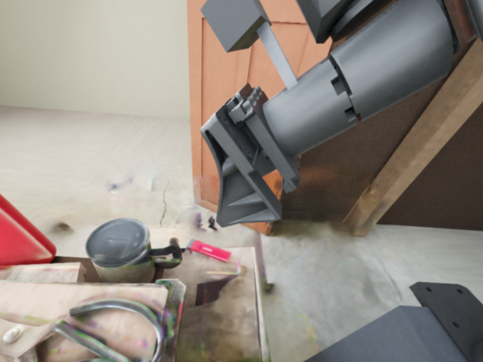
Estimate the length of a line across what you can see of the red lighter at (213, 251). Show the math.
Physical span: about 9.9 cm
Endpoints: (188, 243), (229, 257)
Span in the image = sqrt((229 - 188)^2 + (257 - 243)^2) = 43 px
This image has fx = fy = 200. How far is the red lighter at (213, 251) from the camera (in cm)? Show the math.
Depth = focal length * physical span / span in the image = 200 * 9.9 / 43 = 46.0 cm
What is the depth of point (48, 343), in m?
0.188
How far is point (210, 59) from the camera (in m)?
0.830
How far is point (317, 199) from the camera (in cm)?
126.0
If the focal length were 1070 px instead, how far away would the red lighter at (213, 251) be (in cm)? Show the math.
Depth = focal length * physical span / span in the image = 1070 * 9.9 / 43 = 246.3 cm
